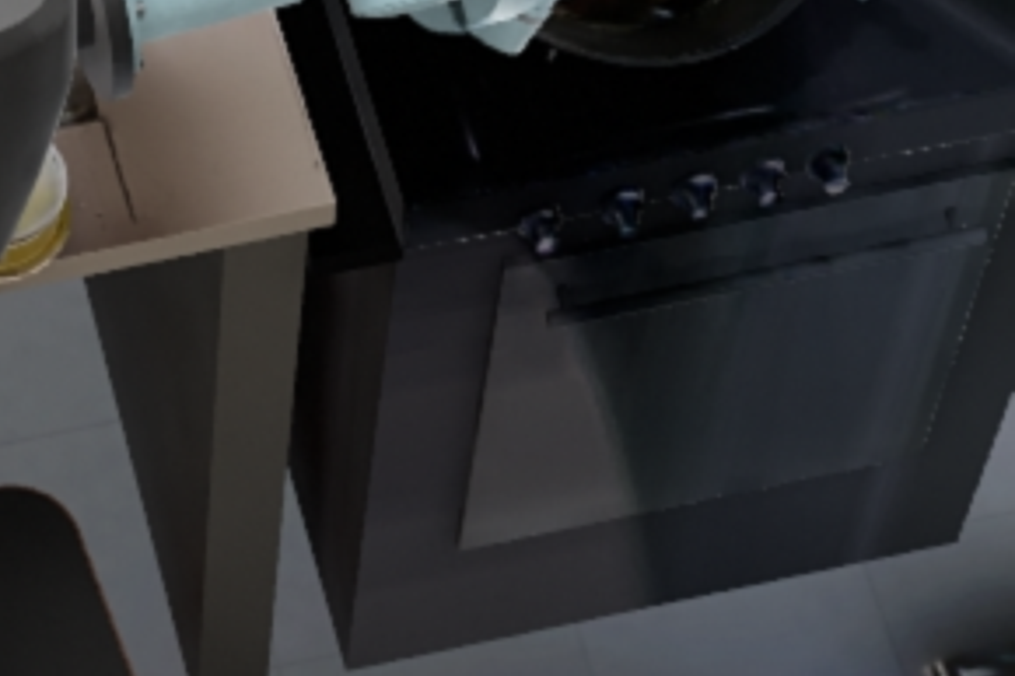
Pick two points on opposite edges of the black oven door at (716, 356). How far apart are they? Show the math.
True size ≈ 46.5 cm
Edges: (476, 405), (972, 305)
Apparent size = sqrt((972 - 476)^2 + (405 - 305)^2) = 506 px
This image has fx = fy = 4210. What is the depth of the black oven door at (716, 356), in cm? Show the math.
Depth = focal length * true size / apparent size = 4210 * 46.5 / 506 = 386.9 cm
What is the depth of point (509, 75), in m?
3.46
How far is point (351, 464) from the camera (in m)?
3.91
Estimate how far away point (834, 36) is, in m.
3.48
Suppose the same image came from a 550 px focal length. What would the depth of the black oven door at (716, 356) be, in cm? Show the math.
Depth = focal length * true size / apparent size = 550 * 46.5 / 506 = 50.5 cm
